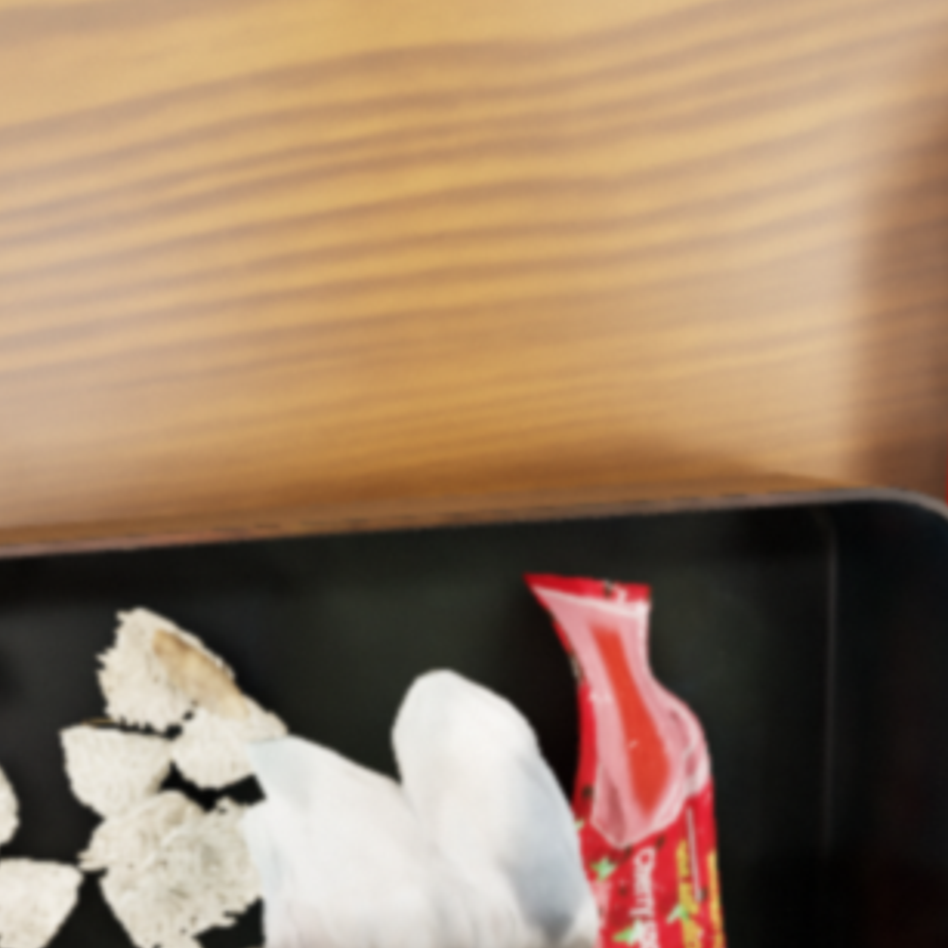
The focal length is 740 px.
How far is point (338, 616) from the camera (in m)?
0.184
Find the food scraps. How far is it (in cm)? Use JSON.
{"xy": [125, 841], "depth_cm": 17.9}
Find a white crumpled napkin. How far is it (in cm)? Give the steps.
Location: (365, 909)
Edge pixels: (262, 890), (580, 847)
Span in the image = √((580 - 262)² + (890 - 847)²) = 321 px
Physical span ≈ 5.5 cm
Distance from the camera = focal length · physical span / span in the image = 740 · 5.5 / 321 = 12.7 cm
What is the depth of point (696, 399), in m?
0.175
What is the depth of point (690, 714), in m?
0.179
